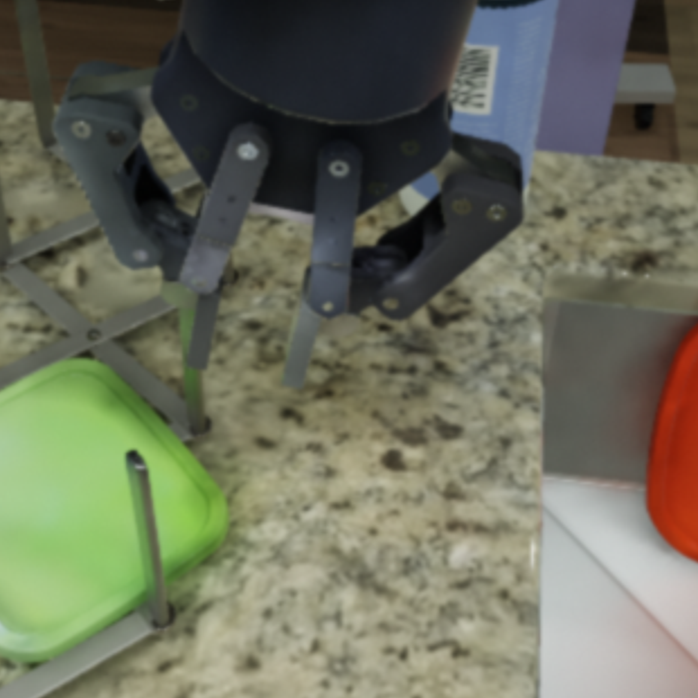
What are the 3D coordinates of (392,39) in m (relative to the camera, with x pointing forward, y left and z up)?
(0.302, -0.010, 0.072)

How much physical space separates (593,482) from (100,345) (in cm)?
29.2

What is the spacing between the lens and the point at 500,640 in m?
0.478

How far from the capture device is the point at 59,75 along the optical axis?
2121 mm

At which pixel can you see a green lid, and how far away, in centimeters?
(7, 505), 49.2 centimeters

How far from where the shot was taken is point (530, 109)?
56.7 cm

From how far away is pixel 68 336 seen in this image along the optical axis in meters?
0.568

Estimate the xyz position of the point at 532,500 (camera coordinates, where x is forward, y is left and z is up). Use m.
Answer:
(0.519, -0.071, -0.058)

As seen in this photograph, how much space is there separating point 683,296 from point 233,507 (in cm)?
23.6

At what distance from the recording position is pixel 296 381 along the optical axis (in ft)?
1.398

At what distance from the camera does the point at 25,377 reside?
539mm

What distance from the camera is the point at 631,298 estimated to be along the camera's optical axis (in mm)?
612

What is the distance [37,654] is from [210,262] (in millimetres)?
158

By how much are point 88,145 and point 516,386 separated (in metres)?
0.256

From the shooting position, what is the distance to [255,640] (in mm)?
475
